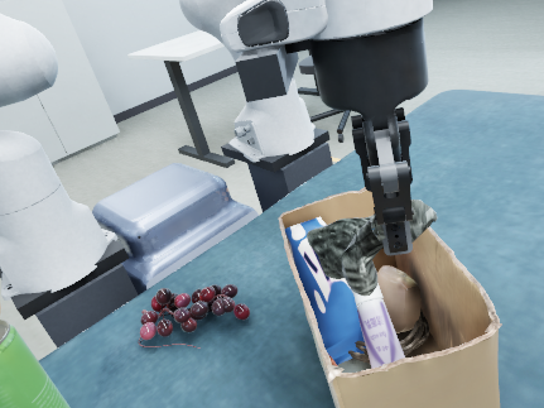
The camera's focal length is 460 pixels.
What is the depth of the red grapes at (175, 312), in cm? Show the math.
Real span ≈ 12.5 cm
Edges: (141, 323), (237, 293)
Span in the image = √((237 − 141)² + (323 − 293)²) = 101 px
Depth = focal length × real span / span in the image = 460 × 12.5 / 101 = 56.9 cm
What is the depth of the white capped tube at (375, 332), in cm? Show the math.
Real span ≈ 3.3 cm
Edges: (363, 337), (393, 327)
Span in the image = √((393 − 363)² + (337 − 327)²) = 32 px
Depth = focal length × real span / span in the image = 460 × 3.3 / 32 = 47.4 cm
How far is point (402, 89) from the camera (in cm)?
28.2
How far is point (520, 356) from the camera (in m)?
0.472
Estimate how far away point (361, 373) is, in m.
0.310
